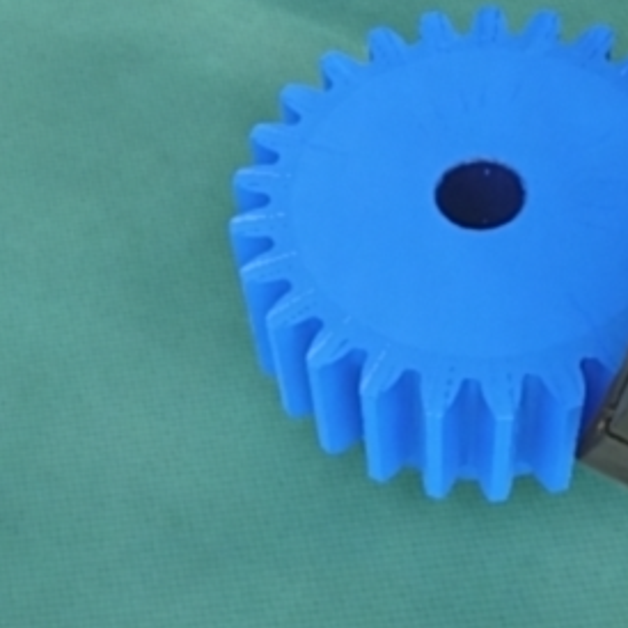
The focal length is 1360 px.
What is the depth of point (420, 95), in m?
0.23
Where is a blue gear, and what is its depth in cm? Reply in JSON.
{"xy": [443, 322], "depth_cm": 20.7}
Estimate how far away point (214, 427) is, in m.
0.26
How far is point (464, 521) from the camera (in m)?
0.25
